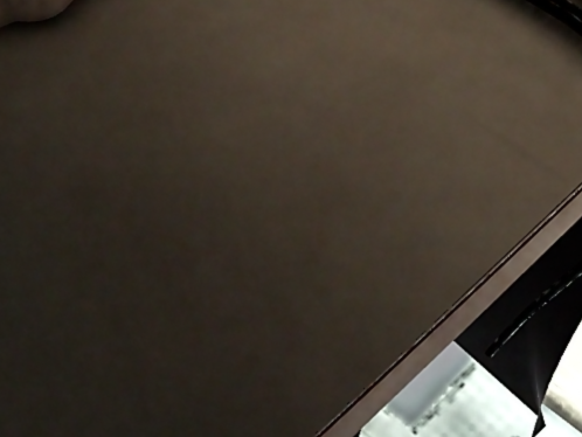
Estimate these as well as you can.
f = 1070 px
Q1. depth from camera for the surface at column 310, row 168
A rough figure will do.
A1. The camera is 25cm from the surface at column 310, row 168.

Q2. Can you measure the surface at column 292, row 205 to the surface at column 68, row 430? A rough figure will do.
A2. It's about 7cm.

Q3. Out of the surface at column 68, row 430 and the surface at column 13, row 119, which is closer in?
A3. The surface at column 68, row 430, it seems.

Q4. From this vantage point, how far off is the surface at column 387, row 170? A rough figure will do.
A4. Around 25cm.

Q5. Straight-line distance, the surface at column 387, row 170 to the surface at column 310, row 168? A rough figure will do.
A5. It comes to 2cm.

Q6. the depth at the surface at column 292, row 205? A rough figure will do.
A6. Maybe 24cm.

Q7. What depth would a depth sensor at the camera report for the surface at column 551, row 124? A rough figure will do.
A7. 27cm or so.

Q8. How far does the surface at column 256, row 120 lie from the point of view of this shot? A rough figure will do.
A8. Close to 26cm.

